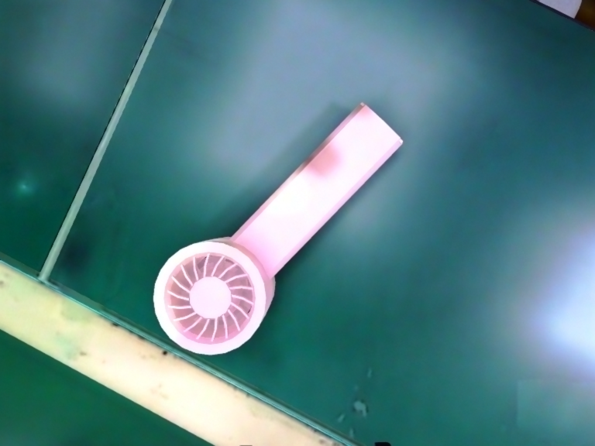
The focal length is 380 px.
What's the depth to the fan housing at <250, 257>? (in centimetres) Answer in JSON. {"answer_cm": 20.6}
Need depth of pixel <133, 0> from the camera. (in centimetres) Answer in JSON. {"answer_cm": 24.7}
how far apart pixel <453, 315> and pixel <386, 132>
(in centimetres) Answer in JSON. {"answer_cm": 12.4}
